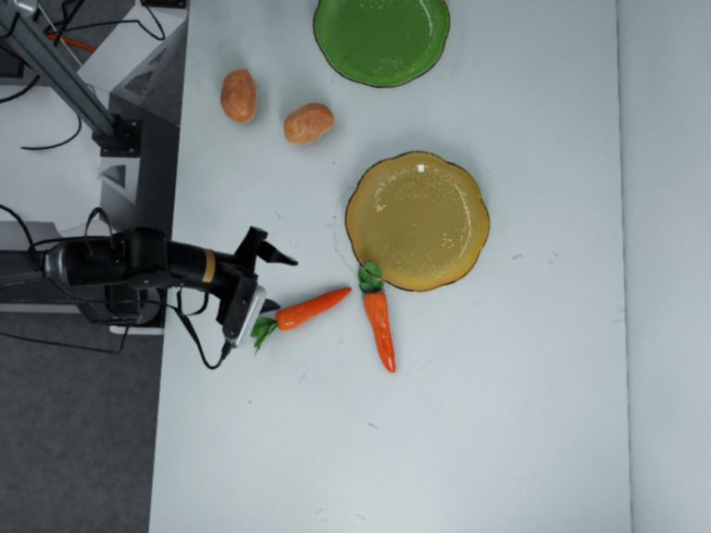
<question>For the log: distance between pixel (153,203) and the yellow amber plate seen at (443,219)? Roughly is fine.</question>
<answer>0.7 metres</answer>
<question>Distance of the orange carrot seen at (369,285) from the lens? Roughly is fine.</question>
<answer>1.2 metres</answer>
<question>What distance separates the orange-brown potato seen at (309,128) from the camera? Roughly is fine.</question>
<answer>1.2 metres</answer>
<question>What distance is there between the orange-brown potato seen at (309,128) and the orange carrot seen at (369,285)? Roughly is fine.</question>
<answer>0.3 metres</answer>
